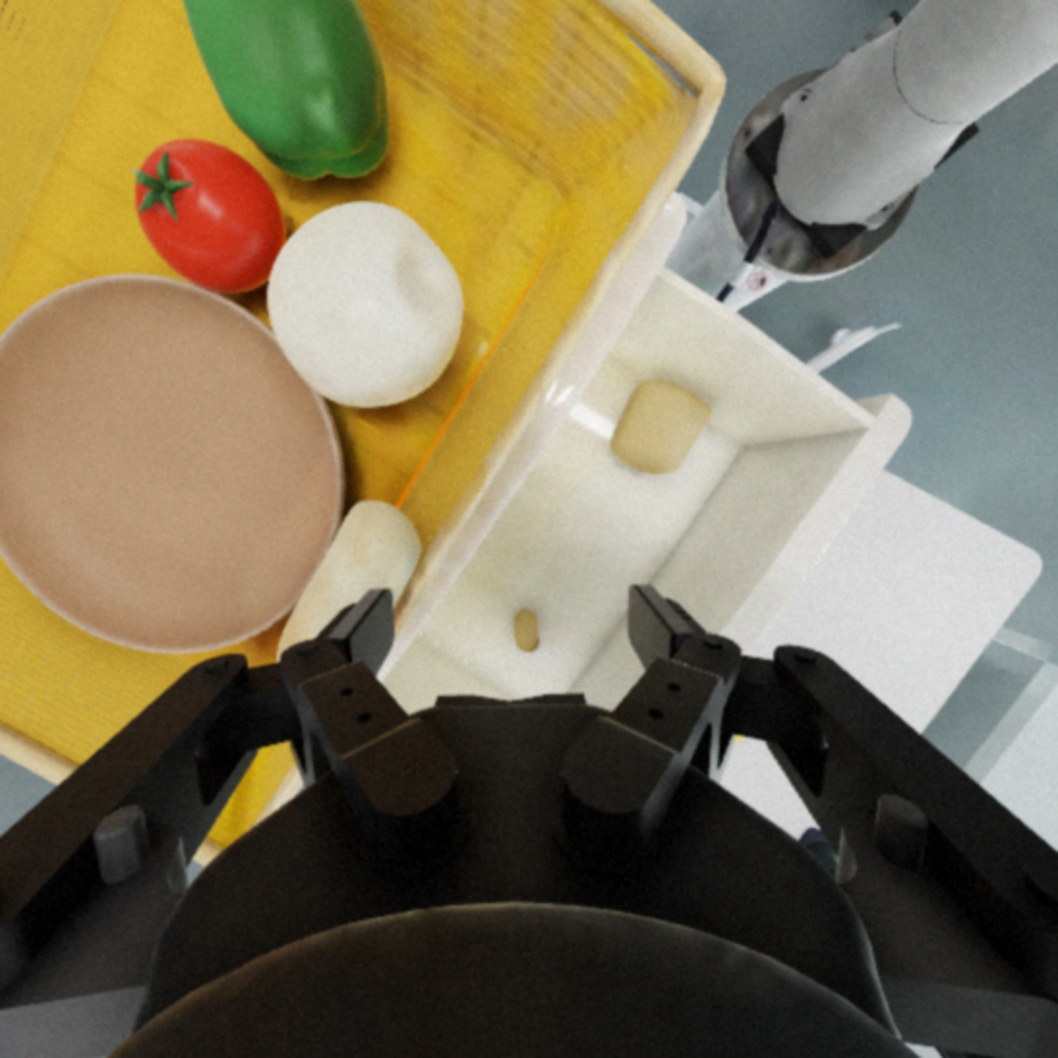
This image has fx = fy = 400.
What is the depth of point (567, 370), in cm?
23.3
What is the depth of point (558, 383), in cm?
23.4
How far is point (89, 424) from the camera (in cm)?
22.6
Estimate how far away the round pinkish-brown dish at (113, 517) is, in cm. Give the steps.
True size: about 19.9 cm
Opposite edges: (62, 618), (242, 307)
Size in pixels = sqrt((242 - 62)^2 + (618 - 307)^2) = 359 px
Depth = focal length * true size / size in pixels = 400 * 19.9 / 359 = 22.2 cm
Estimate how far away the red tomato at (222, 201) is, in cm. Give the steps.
True size: about 5.8 cm
Opposite edges: (163, 260), (255, 169)
Size in pixels = sqrt((255 - 163)^2 + (260 - 169)^2) = 129 px
Depth = focal length * true size / size in pixels = 400 * 5.8 / 129 = 18.0 cm
